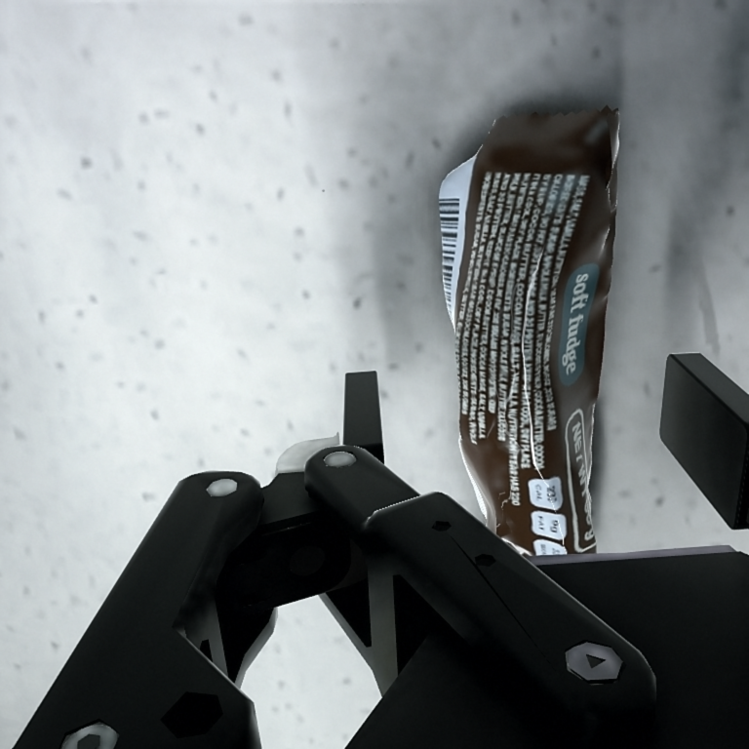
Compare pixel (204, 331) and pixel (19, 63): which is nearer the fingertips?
I'd say pixel (204, 331).
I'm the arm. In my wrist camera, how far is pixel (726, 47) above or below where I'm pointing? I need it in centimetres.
Approximately 7.2 cm up.
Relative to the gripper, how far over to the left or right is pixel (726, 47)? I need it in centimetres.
About 4.5 cm to the right, I think.
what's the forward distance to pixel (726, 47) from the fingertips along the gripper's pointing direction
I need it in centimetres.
Roughly 2.1 cm.
